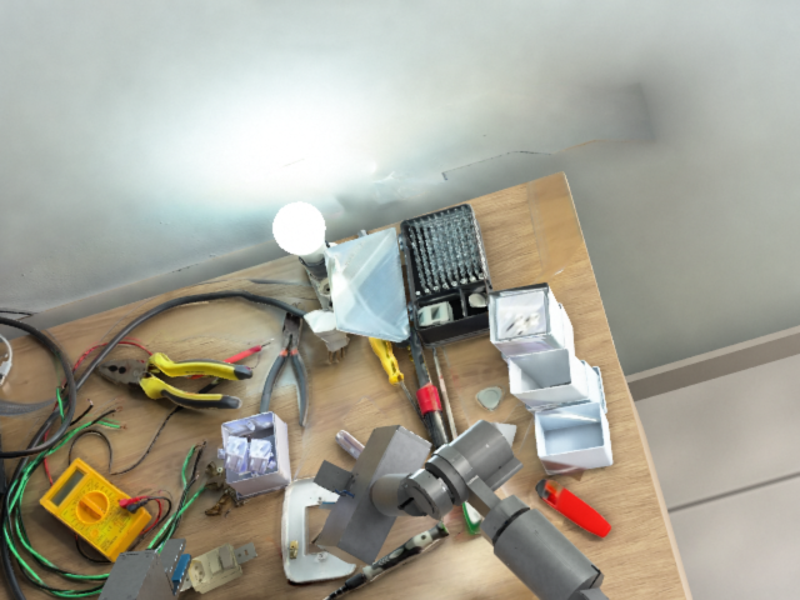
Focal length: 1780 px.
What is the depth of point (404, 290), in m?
2.147
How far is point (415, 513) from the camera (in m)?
1.761
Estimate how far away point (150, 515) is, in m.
2.129
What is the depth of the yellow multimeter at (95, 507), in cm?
210.1
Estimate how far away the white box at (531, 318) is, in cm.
210.1
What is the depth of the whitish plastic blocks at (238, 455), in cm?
216.8
